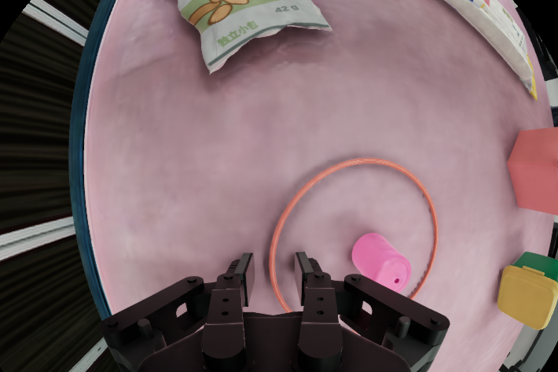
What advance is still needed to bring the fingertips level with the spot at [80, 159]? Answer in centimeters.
1.2 centimetres.

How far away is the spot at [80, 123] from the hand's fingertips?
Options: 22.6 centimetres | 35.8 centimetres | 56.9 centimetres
22.6 centimetres

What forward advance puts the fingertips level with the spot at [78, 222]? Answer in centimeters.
1.2 centimetres.

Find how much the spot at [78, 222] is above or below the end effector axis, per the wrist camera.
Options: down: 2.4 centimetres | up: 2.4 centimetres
up: 2.4 centimetres

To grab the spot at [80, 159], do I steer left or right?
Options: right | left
left

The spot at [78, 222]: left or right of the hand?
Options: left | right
left

